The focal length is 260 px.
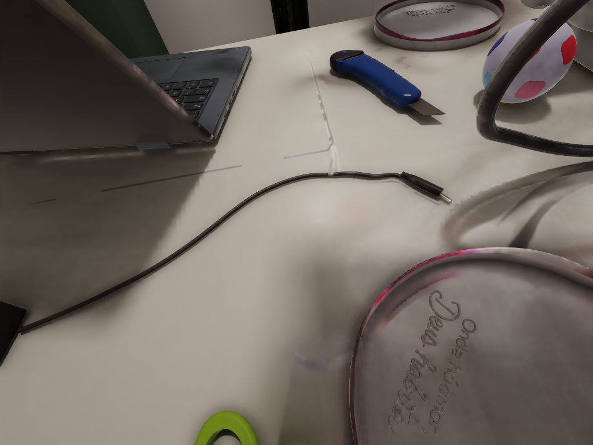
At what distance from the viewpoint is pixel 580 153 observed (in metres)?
0.20

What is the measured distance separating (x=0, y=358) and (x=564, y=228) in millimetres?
404

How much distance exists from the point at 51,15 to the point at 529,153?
0.34 metres

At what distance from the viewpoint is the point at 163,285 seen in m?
0.20

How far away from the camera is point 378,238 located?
19.8 cm

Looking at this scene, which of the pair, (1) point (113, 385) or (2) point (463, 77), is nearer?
(1) point (113, 385)

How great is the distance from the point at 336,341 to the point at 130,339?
14.1cm

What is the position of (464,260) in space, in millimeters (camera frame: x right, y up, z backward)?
(114, -26, -176)

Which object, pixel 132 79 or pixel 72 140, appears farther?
pixel 72 140

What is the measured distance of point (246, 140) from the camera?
0.962 feet

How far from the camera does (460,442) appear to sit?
4.92 inches

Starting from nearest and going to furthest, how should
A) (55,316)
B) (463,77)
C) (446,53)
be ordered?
1. (55,316)
2. (463,77)
3. (446,53)

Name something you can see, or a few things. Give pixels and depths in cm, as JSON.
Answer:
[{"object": "thick black cable", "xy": [483, 115], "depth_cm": 14.4}, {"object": "thin black cable", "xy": [414, 179], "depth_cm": 21.7}, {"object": "blue utility knife", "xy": [409, 96], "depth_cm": 27.0}, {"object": "green scissors handle", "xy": [235, 425], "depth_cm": 13.6}]

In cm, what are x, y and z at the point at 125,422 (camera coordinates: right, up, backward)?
(-9.9, -11.6, -15.1)

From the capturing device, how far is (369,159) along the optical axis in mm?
249

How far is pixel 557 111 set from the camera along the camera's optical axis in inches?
9.89

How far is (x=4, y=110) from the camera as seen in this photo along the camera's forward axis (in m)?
0.22

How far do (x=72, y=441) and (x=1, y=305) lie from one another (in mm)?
111
